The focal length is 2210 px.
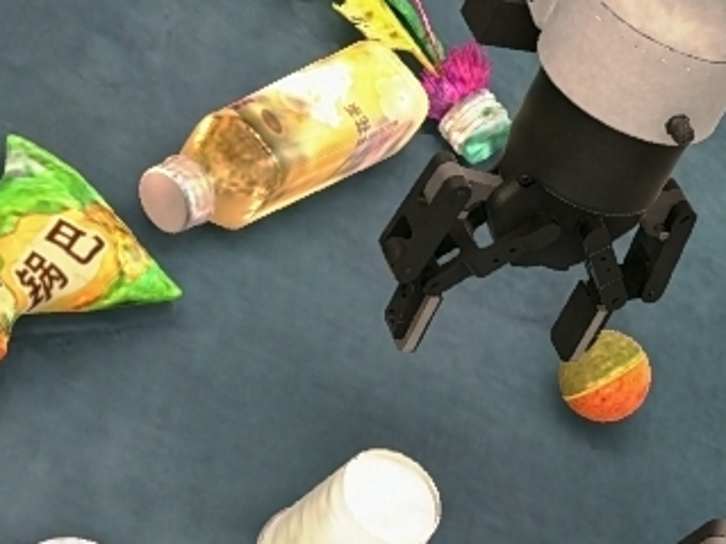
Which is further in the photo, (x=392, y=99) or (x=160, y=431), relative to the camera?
(x=392, y=99)

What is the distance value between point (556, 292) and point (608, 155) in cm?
37.8

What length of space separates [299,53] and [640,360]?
28.4 cm

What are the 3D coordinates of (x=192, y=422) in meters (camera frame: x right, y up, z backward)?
(-0.088, -0.078, -1.154)

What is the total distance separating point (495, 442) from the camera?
1239mm

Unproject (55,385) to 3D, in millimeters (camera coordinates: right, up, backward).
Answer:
(-155, -58, -1129)

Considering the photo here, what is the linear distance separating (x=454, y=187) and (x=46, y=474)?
26.9cm

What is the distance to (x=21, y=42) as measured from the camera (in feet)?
4.10

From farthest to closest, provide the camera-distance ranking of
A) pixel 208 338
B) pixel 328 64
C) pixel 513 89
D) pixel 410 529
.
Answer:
pixel 513 89, pixel 328 64, pixel 208 338, pixel 410 529

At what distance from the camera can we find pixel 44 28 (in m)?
1.26

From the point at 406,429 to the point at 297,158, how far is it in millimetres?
160

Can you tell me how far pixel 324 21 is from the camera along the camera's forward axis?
54.00 inches

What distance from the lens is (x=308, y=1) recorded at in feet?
4.51

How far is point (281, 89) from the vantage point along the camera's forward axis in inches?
48.76

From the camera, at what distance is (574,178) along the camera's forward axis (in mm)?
967

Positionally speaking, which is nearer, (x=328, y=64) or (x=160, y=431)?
(x=160, y=431)

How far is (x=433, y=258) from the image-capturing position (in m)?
1.02
